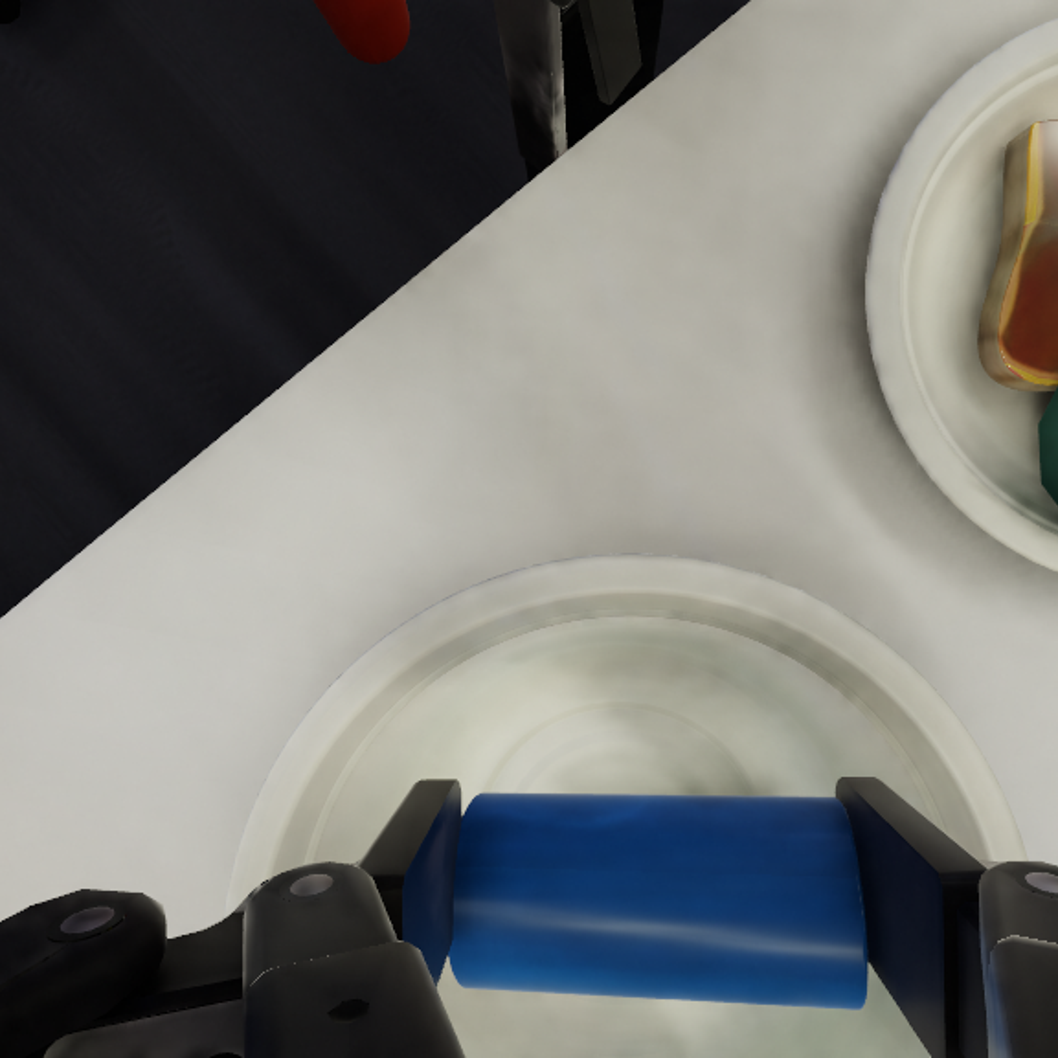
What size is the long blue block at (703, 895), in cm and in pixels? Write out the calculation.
Actual size ≈ 5.8 cm
Endpoints: (454, 883), (863, 904)
Size in the image = sqrt((863 - 454)^2 + (904 - 883)^2) = 410 px
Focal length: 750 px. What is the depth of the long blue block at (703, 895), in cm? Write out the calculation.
Distance from the camera = focal length * actual size / size in the image = 750 * 5.8 / 410 = 10.6 cm
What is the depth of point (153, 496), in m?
0.202
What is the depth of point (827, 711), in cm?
16.6
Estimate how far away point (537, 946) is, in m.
0.108
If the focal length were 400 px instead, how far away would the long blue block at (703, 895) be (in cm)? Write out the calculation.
Distance from the camera = focal length * actual size / size in the image = 400 * 5.8 / 410 = 5.7 cm
